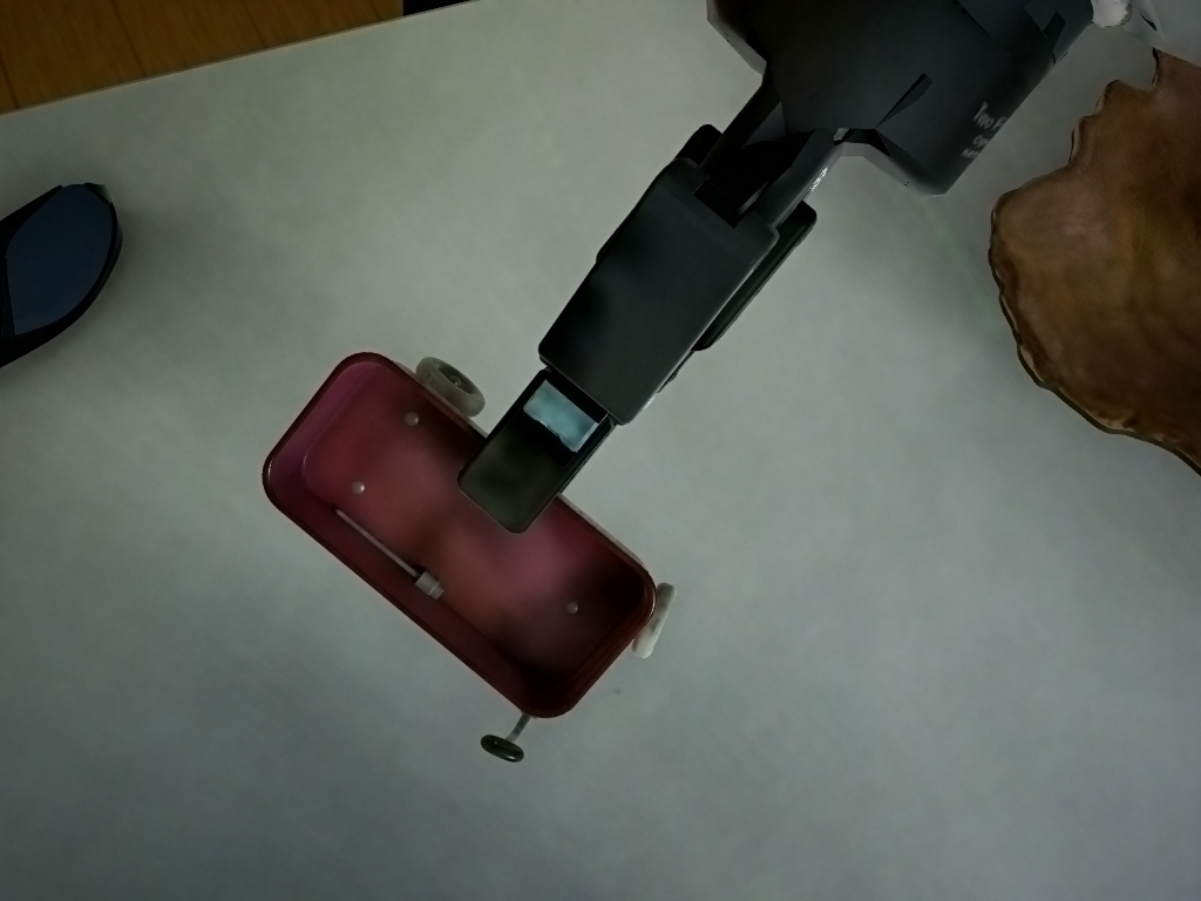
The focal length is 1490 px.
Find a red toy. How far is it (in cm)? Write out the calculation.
Pixel: (373, 411)
Edge pixels: (328, 377), (593, 685)
Size in the image = √((593 − 328)² + (685 − 377)²) = 406 px
Real size ≈ 10.4 cm
Distance from the camera = focal length × real size / size in the image = 1490 × 10.4 / 406 = 38.2 cm
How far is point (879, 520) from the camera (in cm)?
51.8
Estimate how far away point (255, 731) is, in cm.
45.5
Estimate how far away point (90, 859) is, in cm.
42.9
